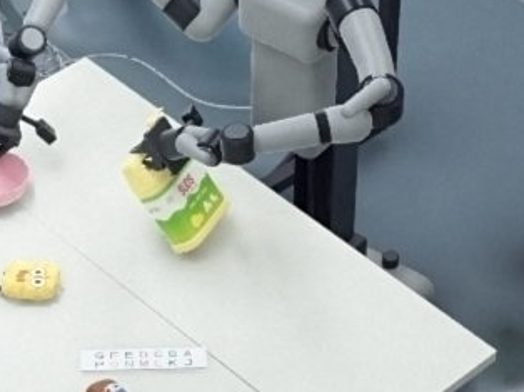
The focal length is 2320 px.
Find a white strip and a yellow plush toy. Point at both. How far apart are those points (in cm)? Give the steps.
White strip: pixel (132, 361), depth ≈ 428.0 cm
Yellow plush toy: pixel (20, 281), depth ≈ 438.5 cm
Offset across the image ≈ 25.9 cm
Depth offset = 438.5 − 428.0 = 10.5 cm
Total distance = √(offset across the image² + depth offset²) = √(25.9² + 10.5²) = 27.9 cm
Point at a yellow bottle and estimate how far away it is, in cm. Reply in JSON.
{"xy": [192, 211], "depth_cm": 446.8}
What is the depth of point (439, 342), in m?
4.33
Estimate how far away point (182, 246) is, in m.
4.47
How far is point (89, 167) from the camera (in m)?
4.69
